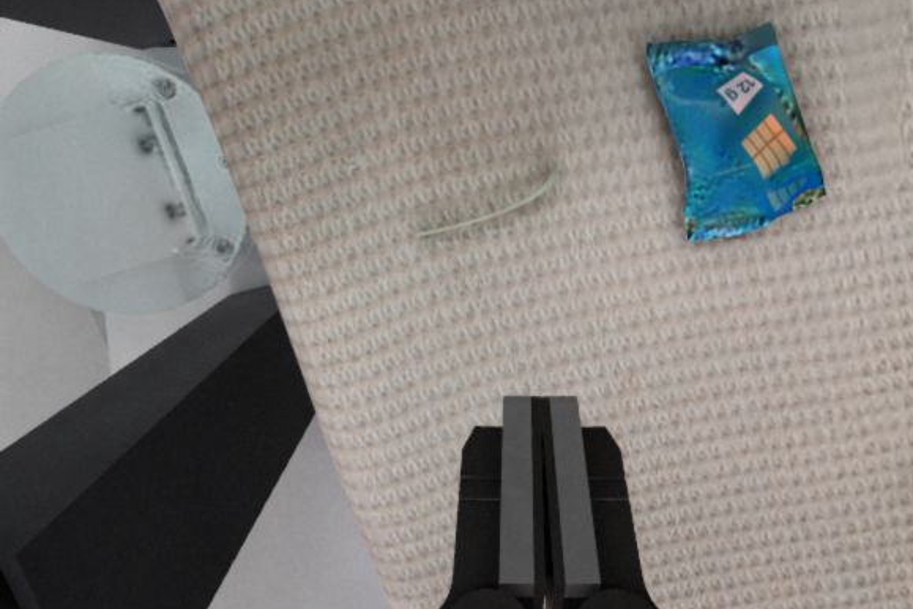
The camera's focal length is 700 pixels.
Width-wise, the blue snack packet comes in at 5.5 centimeters.
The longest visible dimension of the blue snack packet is 8.4 centimeters.
